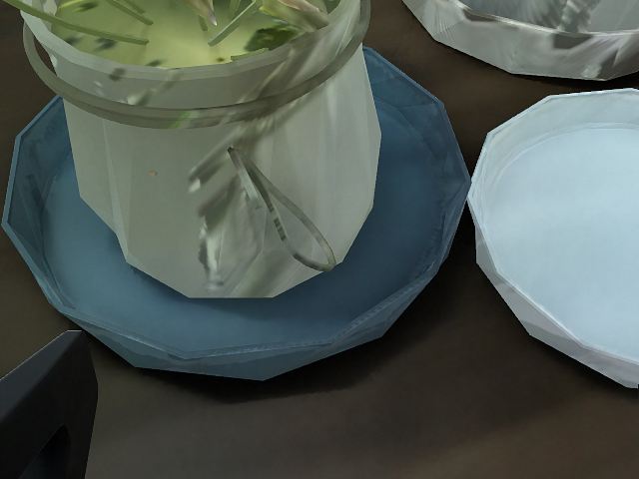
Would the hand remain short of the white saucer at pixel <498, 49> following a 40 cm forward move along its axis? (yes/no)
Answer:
no
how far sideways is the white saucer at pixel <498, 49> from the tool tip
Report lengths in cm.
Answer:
Roughly 5.8 cm to the right.
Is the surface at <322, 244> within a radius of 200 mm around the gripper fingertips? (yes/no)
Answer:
yes
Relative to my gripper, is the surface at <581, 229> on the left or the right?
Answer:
Right, as far as I can tell.
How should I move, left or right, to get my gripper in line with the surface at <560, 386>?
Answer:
Pretty sure it's right.
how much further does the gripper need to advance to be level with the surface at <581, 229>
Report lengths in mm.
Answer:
Still 102 mm.
